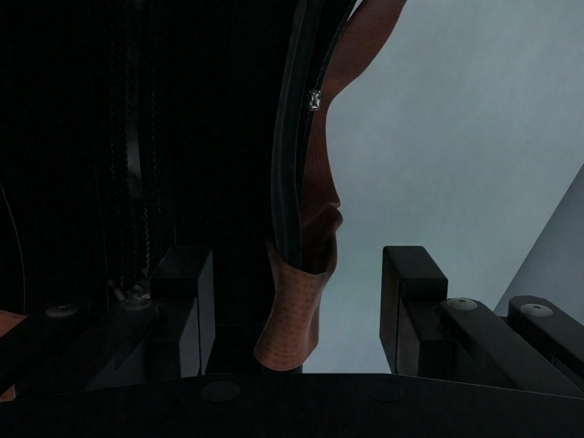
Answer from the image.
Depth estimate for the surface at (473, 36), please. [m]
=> 0.354 meters.
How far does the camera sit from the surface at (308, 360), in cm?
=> 39.3 centimeters.
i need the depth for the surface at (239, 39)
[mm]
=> 134 millimeters.
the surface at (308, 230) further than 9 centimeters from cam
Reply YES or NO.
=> YES.
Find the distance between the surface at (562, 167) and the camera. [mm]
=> 427 millimeters.
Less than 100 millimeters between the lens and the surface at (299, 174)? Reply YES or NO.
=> NO.
